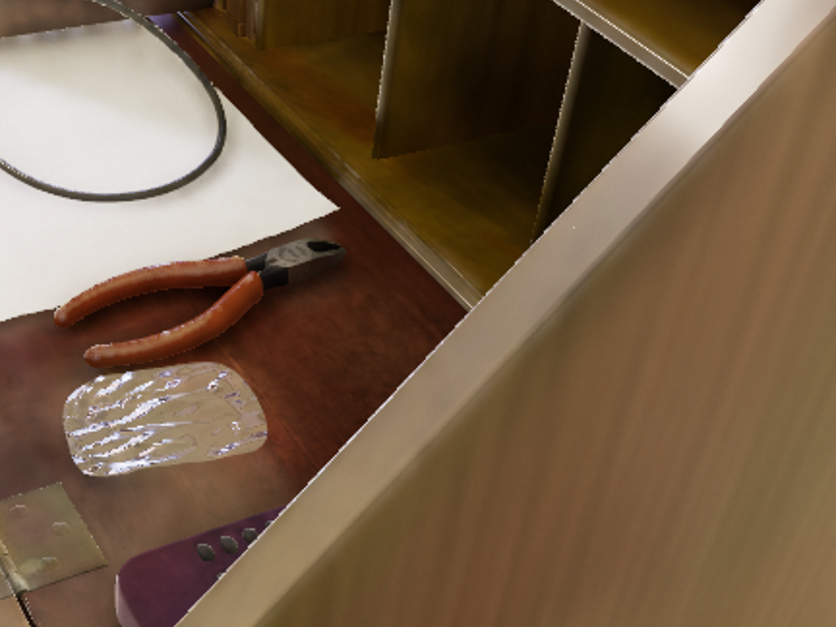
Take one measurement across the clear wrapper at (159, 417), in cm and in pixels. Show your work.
True span ≈ 7.2 cm
Edge pixels: (65, 432), (259, 402)
Span in pixels = √((259 - 65)² + (432 - 402)²) = 196 px
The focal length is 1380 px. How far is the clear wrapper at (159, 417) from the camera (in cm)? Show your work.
Depth = focal length × true span / span in pixels = 1380 × 7.2 / 196 = 50.7 cm
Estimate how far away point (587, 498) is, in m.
0.417
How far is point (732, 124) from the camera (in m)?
0.341
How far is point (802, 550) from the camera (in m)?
0.528
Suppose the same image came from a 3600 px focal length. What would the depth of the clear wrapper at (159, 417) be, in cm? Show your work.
Depth = focal length × true span / span in pixels = 3600 × 7.2 / 196 = 132.2 cm
